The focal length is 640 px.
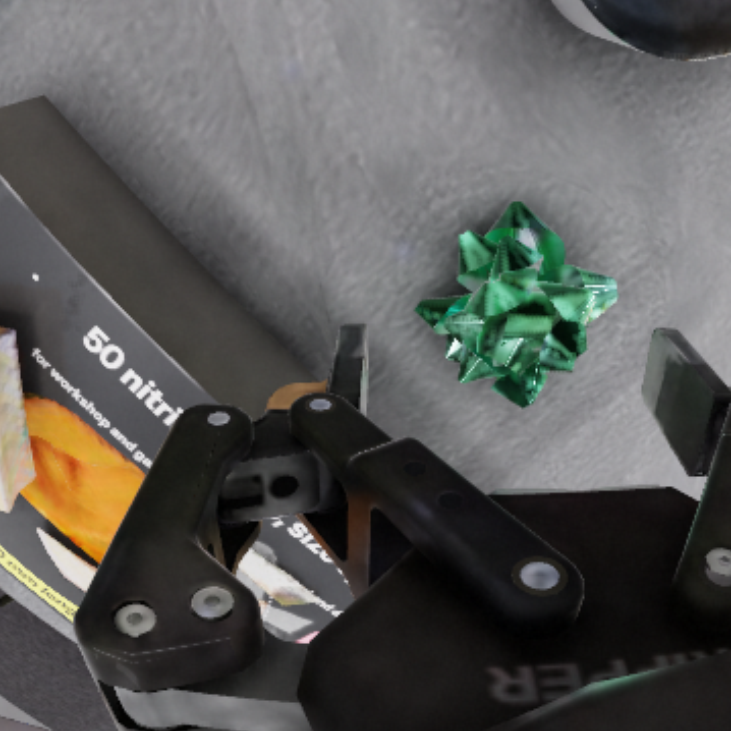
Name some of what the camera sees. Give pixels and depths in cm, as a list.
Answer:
- green bow (510, 271): 18.5 cm

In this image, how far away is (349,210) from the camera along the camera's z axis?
0.205m

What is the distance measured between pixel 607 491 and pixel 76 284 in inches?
5.41

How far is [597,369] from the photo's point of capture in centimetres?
22.6

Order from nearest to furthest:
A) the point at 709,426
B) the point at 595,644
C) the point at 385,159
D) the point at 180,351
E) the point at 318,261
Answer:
1. the point at 595,644
2. the point at 709,426
3. the point at 180,351
4. the point at 385,159
5. the point at 318,261

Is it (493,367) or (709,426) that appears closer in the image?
(709,426)

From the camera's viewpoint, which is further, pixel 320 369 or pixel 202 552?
pixel 320 369

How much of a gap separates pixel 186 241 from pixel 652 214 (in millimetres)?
159

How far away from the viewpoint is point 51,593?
21.7 centimetres

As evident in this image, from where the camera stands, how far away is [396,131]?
7.46 inches

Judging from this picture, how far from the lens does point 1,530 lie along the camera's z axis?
0.668 ft

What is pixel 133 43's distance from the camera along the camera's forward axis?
180mm

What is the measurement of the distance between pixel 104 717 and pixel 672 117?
205.3 cm

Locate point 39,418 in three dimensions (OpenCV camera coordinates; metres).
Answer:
(-0.100, 0.018, 0.182)

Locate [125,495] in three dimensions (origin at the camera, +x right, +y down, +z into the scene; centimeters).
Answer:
(-7.7, 4.3, 19.5)

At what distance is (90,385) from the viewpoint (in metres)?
0.173

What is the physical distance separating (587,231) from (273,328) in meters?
0.113

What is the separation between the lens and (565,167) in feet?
0.637
